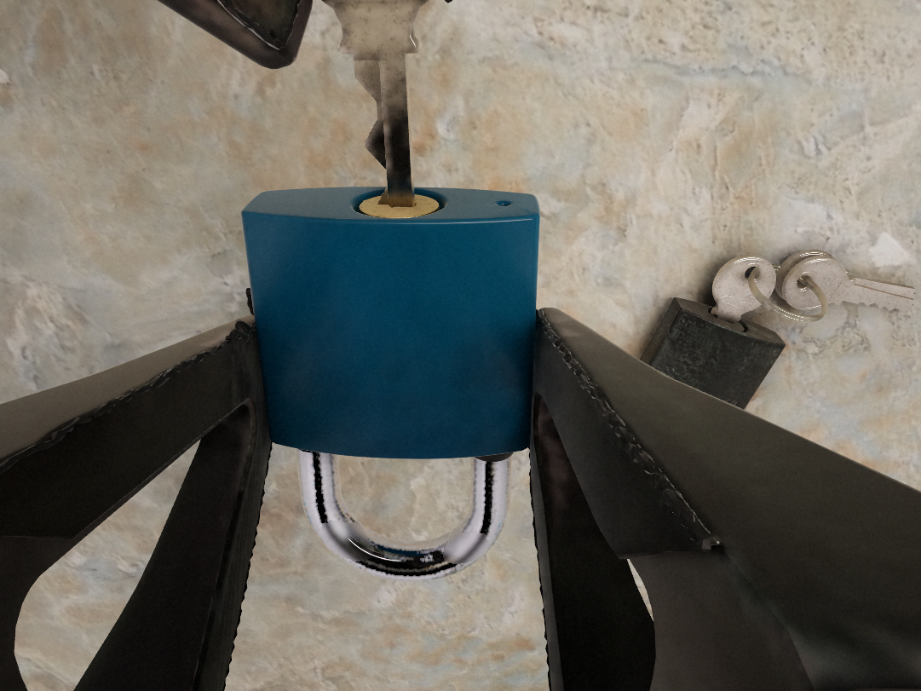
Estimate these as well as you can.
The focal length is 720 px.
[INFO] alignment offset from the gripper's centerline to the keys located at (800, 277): right: 10 centimetres; down: 3 centimetres
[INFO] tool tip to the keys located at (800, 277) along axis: 8 centimetres
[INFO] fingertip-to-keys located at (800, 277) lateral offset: right: 10 centimetres
